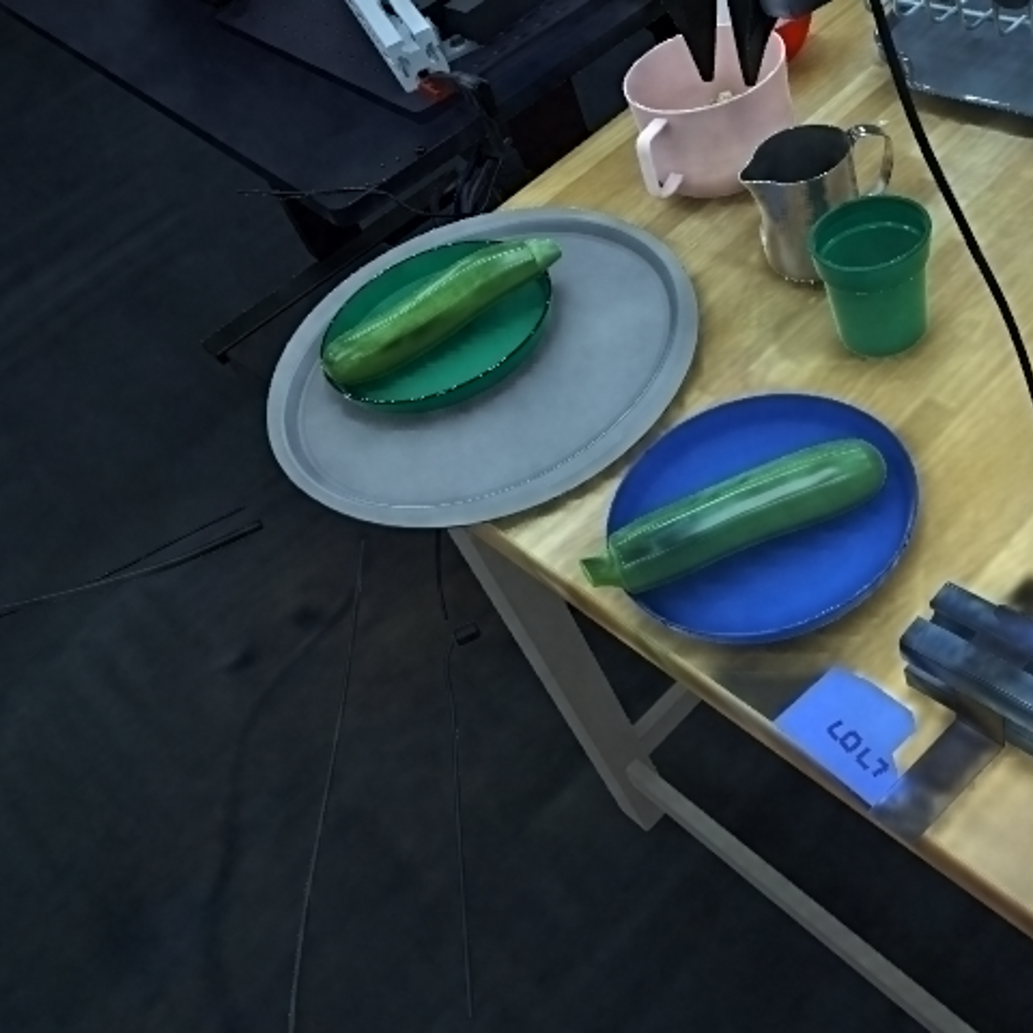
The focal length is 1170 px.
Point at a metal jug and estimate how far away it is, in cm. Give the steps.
Pixel: (786, 179)
Edge pixels: (766, 244), (851, 127)
Span in pixels = √((851 - 766)² + (244 - 127)²) = 145 px
Real span ≈ 9.7 cm
Depth = focal length × real span / span in pixels = 1170 × 9.7 / 145 = 78.3 cm
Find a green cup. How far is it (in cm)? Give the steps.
Pixel: (889, 302)
Edge pixels: (869, 196), (869, 356)
Span in pixels = 356 - 196 = 160 px
Real span ≈ 10.1 cm
Depth = focal length × real span / span in pixels = 1170 × 10.1 / 160 = 73.9 cm
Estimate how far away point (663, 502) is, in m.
0.73
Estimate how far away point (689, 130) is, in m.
0.87
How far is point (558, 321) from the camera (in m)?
0.87
